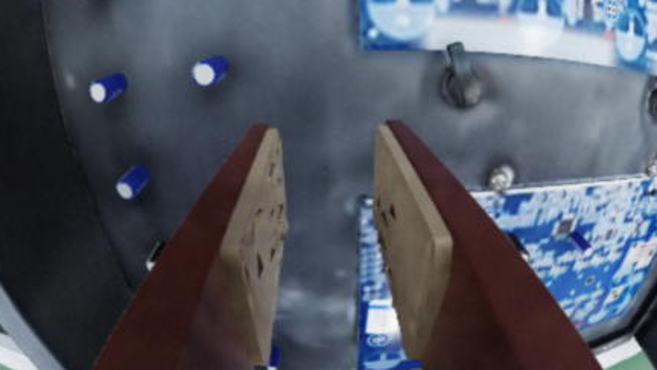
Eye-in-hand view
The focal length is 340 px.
Query: In which direction and by how much should the end effector translate sideways to align with the spot at (593, 165)? (in inches)
Result: Right by 3.7 inches.
Query: How far is it from the fingertips to the spot at (311, 44)? (in inches)
Result: 1.3 inches.
Query: How far in front of the end effector tip, along its axis, is the spot at (593, 165)? (in inches)
Result: 0.7 inches.
